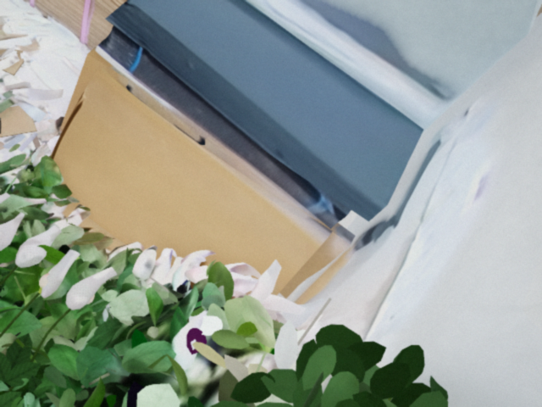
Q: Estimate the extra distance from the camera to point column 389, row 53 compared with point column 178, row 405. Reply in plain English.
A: The gap is 38.7 cm.
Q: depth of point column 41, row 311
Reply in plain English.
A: Around 87.7 cm.
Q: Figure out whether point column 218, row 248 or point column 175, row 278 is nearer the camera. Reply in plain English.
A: That's point column 175, row 278.
